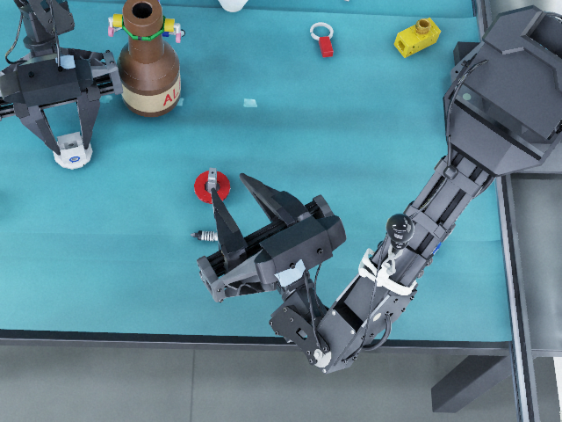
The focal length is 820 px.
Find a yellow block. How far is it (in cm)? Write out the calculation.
Location: (408, 40)
Endpoints: (397, 49), (436, 25)
Apparent size = sqrt((436 - 397)**2 + (49 - 25)**2) = 46 px
Physical size ~ 6.1 cm
Depth = focal length * physical size / apparent size = 820 * 6.1 / 46 = 108.7 cm
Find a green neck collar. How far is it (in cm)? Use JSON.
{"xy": [169, 26], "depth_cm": 92.2}
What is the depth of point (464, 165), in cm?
71.7
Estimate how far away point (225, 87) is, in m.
1.074
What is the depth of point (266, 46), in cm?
110.7
